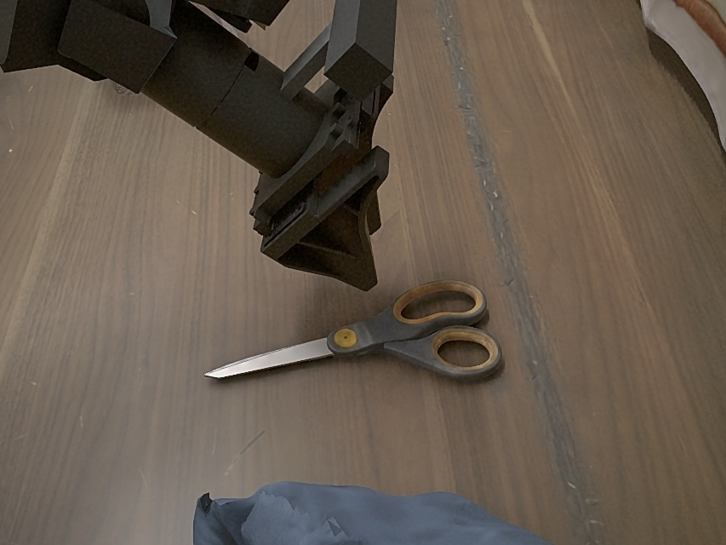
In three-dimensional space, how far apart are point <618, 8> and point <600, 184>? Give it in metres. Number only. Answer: 0.318
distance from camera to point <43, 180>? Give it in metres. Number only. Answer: 0.683
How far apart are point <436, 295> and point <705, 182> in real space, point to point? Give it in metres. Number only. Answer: 0.279
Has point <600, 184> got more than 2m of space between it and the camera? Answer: no
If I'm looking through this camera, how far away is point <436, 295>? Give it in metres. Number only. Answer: 0.611
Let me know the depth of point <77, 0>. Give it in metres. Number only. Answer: 0.383
